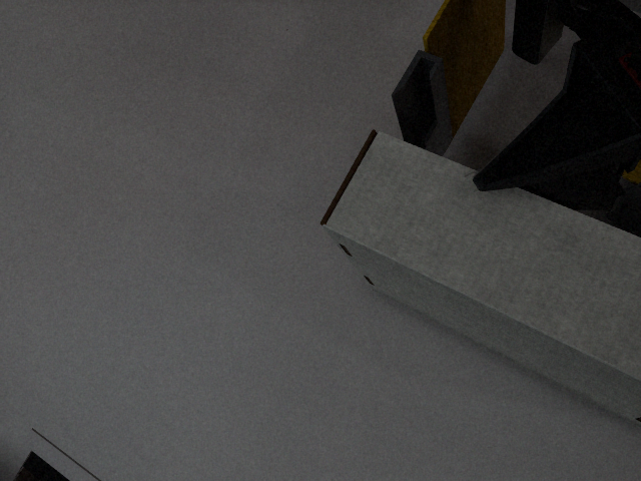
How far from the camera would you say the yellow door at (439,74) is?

Estimated at 386 mm.

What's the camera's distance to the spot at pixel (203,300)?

Approximately 547 mm.

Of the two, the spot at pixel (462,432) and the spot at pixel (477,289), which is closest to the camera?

The spot at pixel (477,289) is nearer.

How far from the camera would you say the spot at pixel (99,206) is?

Maybe 604 mm.

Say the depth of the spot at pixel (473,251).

Estimated at 336 mm.

